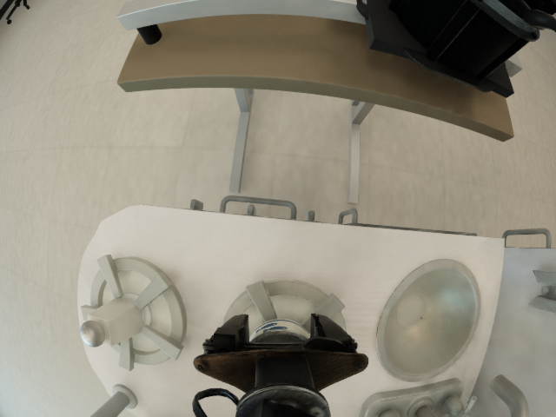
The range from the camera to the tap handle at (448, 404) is 0.198m.
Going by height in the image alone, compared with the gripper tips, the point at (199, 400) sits lower.
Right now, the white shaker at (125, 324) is 0.155m from the gripper tips.
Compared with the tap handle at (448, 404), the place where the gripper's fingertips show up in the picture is higher.
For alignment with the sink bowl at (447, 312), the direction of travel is right.
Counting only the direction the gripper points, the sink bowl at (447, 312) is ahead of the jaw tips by 0.094m.
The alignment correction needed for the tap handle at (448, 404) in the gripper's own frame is 0.220m to the right and 0.157m down.
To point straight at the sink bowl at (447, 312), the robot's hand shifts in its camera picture down.
